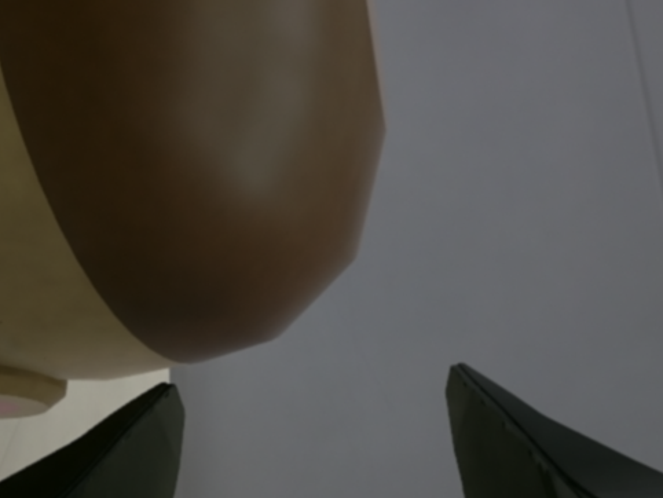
What is the lateral distance, with direction, from the gripper tips to point (77, 197)? Reply in plain English.
Probably 4.3 cm left.
gripper has to go right for point (284, 343)?
No.
Please estimate how far point (284, 343) lies ahead of the gripper tips along its pointing axis. Reply in plain English.
I'd say 25.5 cm.
How far ahead along the tool axis is point (77, 197) from the TCP? Reply in plain English.
Something like 1.8 cm.
